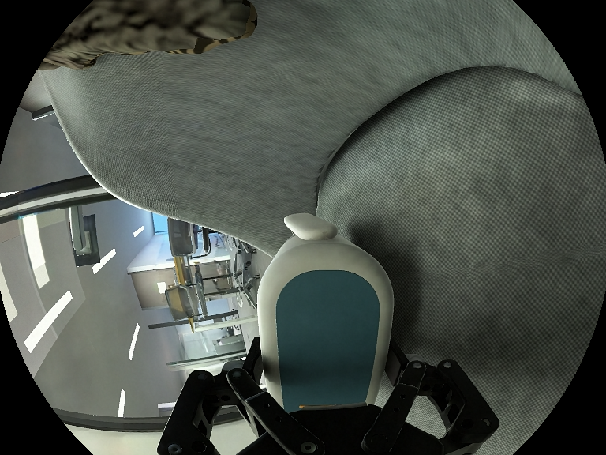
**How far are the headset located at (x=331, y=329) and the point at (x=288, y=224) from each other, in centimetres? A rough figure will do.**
About 10 centimetres, straight-line.

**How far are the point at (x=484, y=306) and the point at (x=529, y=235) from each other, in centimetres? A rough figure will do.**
About 5 centimetres, straight-line.

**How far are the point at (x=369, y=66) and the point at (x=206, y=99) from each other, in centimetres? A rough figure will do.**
About 13 centimetres, straight-line.

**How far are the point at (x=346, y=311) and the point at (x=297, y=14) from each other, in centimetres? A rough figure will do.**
About 17 centimetres, straight-line.

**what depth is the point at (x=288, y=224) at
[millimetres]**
Approximately 177 millimetres.

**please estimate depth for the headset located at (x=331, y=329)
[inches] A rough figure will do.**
Around 4 inches.

